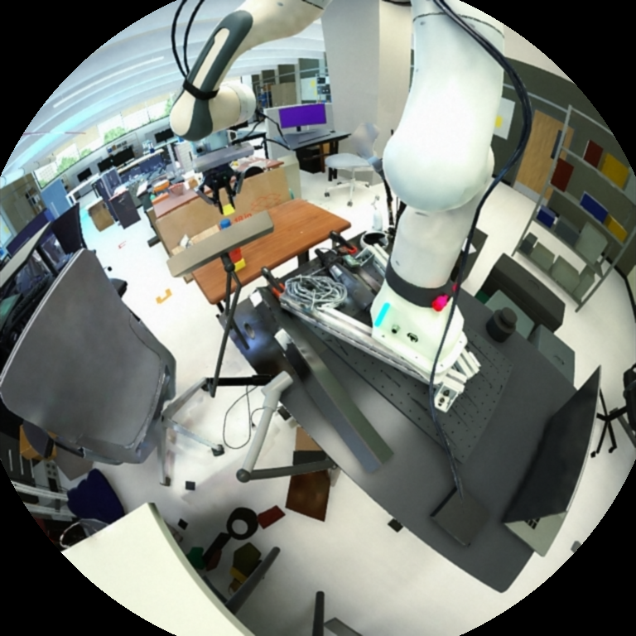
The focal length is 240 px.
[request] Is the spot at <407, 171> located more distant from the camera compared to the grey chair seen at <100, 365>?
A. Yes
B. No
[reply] B.
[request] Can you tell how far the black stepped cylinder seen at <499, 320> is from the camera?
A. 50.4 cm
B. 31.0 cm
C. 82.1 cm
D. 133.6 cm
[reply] A.
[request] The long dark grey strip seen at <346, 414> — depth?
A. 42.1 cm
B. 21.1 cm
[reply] A.
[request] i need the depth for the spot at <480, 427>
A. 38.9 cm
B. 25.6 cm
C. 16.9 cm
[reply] A.
